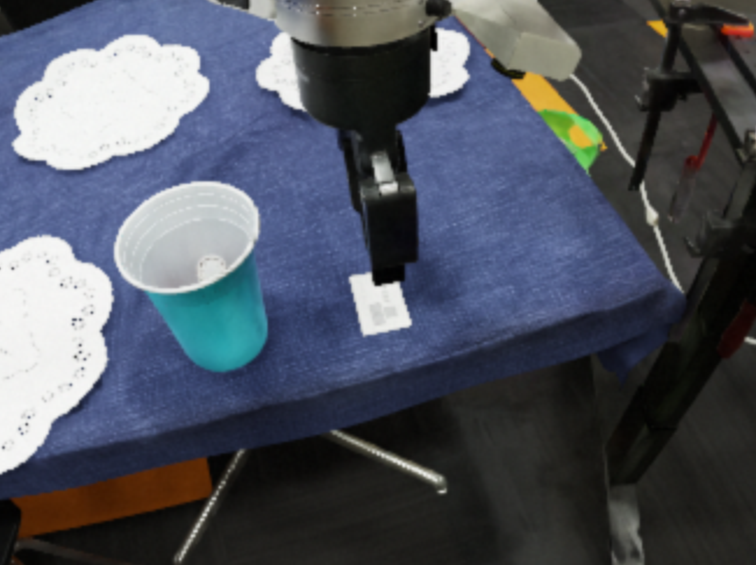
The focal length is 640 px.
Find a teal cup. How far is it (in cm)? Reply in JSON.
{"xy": [219, 303], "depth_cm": 40.1}
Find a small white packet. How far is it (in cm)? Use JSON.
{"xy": [380, 303], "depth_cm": 49.3}
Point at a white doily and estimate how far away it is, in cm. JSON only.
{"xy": [140, 126], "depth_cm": 68.4}
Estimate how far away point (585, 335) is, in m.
0.50
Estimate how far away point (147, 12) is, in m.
0.89
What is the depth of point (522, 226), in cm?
54.2
